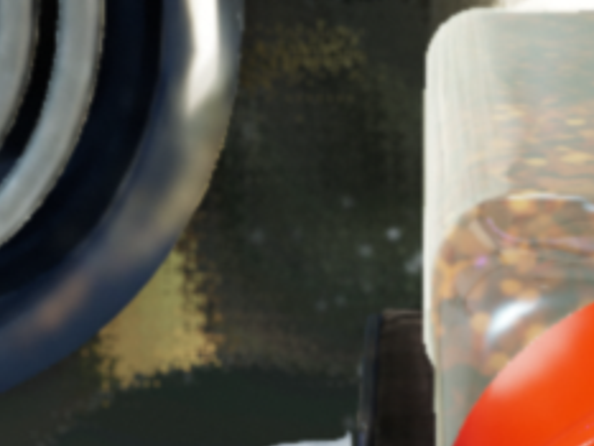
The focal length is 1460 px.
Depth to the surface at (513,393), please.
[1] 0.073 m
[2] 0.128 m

[2]

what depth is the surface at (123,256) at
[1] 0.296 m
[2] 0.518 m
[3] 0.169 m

[1]

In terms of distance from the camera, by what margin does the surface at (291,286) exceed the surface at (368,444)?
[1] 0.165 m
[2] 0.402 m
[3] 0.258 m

[1]

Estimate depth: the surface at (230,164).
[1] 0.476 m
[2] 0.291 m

[2]

